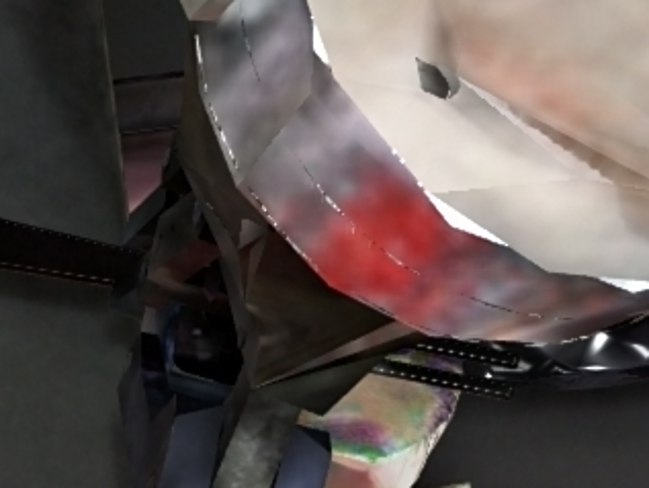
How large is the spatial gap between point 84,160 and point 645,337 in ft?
0.60

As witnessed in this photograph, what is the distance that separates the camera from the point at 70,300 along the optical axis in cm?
56.9

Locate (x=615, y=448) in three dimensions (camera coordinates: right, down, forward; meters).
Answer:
(0.077, 0.054, 0.709)

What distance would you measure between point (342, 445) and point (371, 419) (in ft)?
0.04

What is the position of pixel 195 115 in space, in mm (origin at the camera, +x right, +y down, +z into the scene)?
(-19, -19, 391)

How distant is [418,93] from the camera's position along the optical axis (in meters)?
0.29

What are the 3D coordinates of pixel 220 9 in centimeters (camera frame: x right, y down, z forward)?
(-1.3, -2.9, 32.9)

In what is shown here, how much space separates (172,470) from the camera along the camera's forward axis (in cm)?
42.5

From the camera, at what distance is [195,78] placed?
0.39 meters

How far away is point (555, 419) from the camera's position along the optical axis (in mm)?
710

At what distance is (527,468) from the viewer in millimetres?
706

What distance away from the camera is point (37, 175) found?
57.5 centimetres

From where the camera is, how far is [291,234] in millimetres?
341

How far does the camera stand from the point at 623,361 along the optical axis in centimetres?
69.4

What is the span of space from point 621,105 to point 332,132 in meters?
0.06
